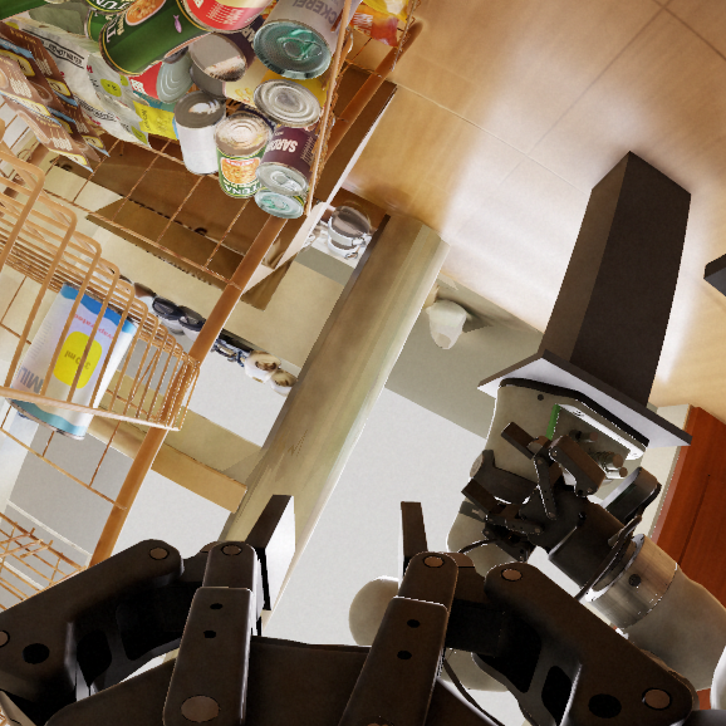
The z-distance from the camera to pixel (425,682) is 65 mm.
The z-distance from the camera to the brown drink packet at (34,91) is 308 mm.
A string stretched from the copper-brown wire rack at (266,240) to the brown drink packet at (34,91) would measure 289 mm.
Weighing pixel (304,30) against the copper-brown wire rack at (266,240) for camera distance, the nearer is pixel (304,30).
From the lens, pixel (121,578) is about 93 mm away.
